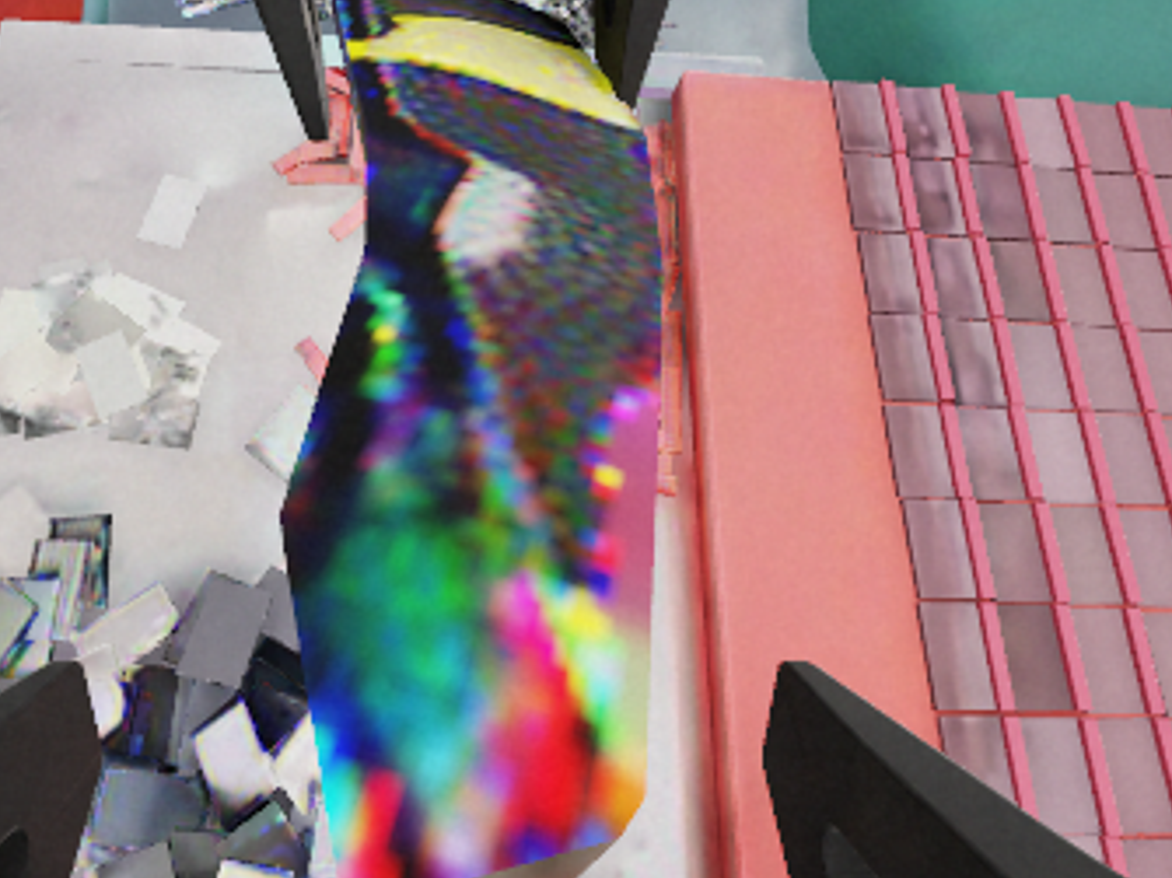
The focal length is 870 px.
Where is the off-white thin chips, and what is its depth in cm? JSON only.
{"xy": [36, 386], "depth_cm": 29.7}
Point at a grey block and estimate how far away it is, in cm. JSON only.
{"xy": [232, 634], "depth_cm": 25.9}
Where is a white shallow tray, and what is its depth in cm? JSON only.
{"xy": [43, 103], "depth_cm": 33.9}
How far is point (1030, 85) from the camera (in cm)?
36.6
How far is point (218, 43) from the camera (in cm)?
34.7
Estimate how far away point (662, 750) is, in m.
0.26
